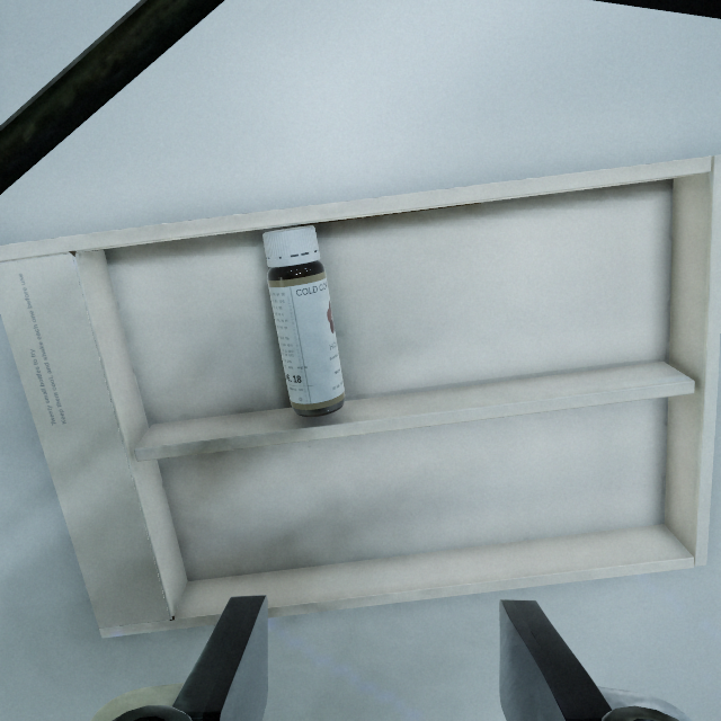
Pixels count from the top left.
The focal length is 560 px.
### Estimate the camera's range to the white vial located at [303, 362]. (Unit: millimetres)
230 millimetres

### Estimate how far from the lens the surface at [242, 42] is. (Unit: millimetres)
221 millimetres

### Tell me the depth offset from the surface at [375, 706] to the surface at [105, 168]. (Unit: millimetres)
-81 millimetres

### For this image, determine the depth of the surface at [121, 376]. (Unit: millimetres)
242 millimetres

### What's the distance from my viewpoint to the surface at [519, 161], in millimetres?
235 millimetres

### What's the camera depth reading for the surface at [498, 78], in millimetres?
226 millimetres

